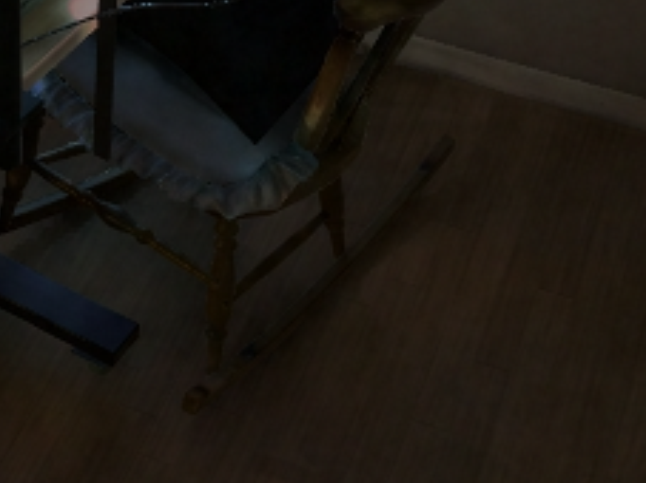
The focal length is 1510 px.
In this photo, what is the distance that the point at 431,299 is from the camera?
2437 millimetres

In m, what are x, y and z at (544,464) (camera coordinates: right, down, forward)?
(0.314, 0.319, 2.238)

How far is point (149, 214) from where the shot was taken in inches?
98.47

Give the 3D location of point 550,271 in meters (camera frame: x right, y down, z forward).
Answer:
(0.363, 0.047, 2.509)

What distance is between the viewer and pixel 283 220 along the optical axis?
2.525 meters

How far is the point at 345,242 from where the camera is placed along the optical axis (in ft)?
8.215

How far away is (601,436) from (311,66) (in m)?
0.721

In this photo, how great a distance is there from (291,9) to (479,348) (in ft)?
2.203

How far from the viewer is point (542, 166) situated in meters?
2.684

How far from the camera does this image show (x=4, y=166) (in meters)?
1.523

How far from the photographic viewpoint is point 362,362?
2.331 m

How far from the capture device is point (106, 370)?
2244 millimetres

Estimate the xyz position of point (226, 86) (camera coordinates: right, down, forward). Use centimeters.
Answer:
(-12.7, -20.4, 198.5)

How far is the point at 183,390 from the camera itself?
88.72 inches
